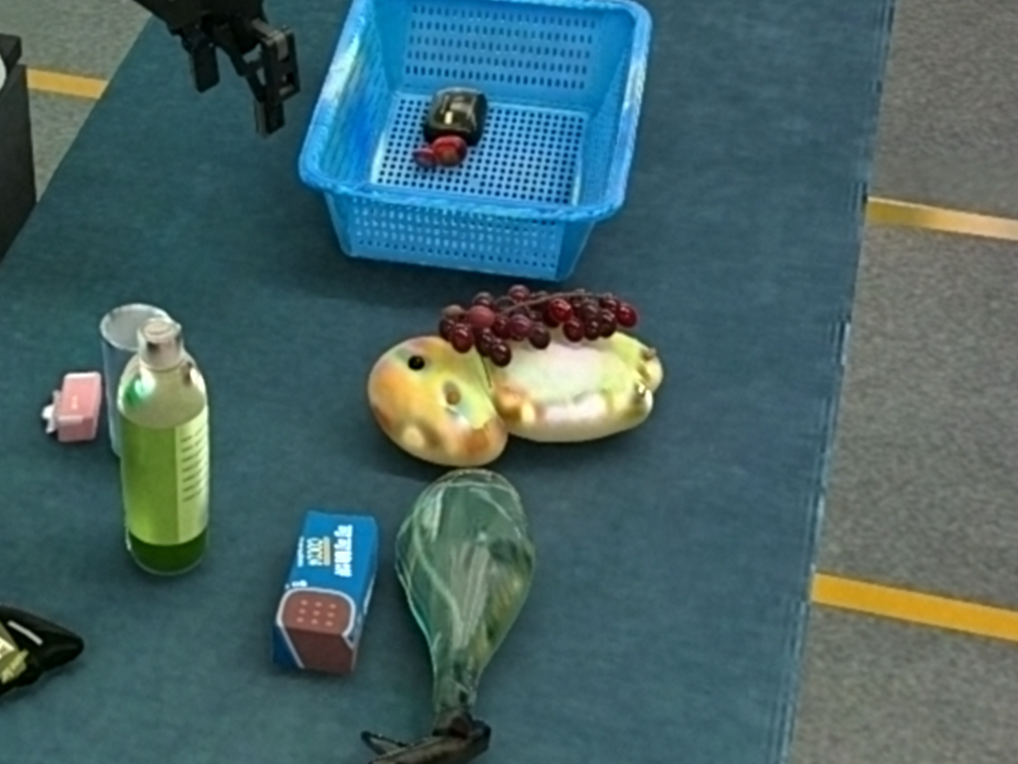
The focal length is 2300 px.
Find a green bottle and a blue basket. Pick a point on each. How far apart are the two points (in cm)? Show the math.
Green bottle: pixel (173, 506), depth: about 162.1 cm
Blue basket: pixel (619, 26), depth: about 207.4 cm
Offset in the image plane: about 58.2 cm
Depth offset = 207.4 - 162.1 = 45.3 cm
Total distance = sqrt(offset in the image plane^2 + depth offset^2) = sqrt(58.2^2 + 45.3^2) = 73.8 cm
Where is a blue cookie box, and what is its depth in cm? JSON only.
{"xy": [339, 561], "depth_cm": 162.8}
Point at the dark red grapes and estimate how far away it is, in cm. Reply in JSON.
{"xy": [568, 314], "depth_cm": 172.9}
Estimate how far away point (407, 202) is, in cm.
184.6
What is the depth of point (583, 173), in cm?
204.6
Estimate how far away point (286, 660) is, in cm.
160.1
